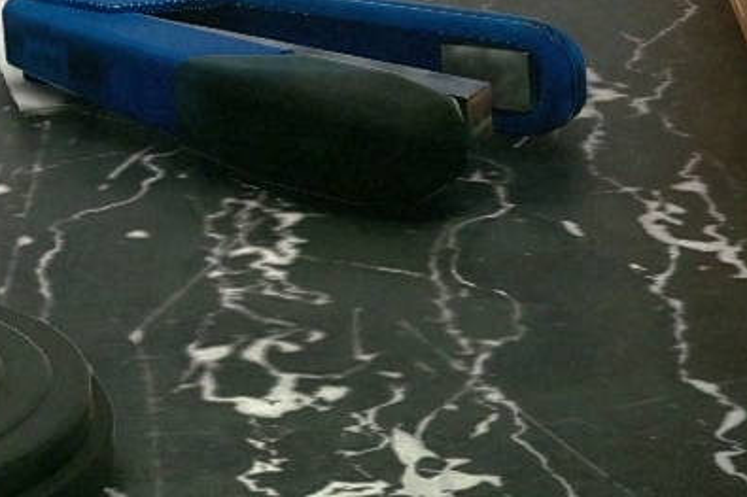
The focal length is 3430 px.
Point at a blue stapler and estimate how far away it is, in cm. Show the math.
Pixel: (392, 63)
Endpoints: (6, 51), (562, 126)
Apparent size = √((562 - 6)² + (126 - 51)²) = 561 px
Physical size ≈ 14.9 cm
Distance = focal length · physical size / apparent size = 3430 · 14.9 / 561 = 91.1 cm
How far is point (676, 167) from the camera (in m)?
0.843
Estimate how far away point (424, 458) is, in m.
0.693
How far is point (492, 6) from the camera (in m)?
0.972
